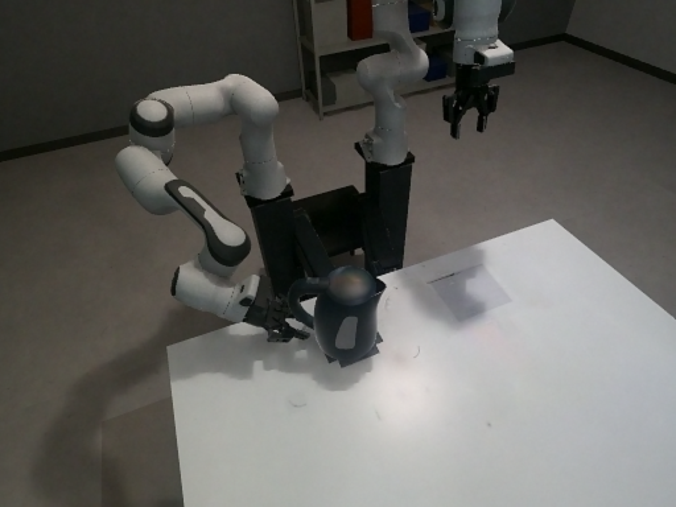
From the lens, pixel (x=12, y=498) is about one hundred fifty-one centimetres away.
Checking pixel (x=85, y=396) against the kettle at (x=349, y=301), the one with less depth is the kettle at (x=349, y=301).
The estimated depth of pixel (x=163, y=182) from the camera is ninety-seven centimetres.
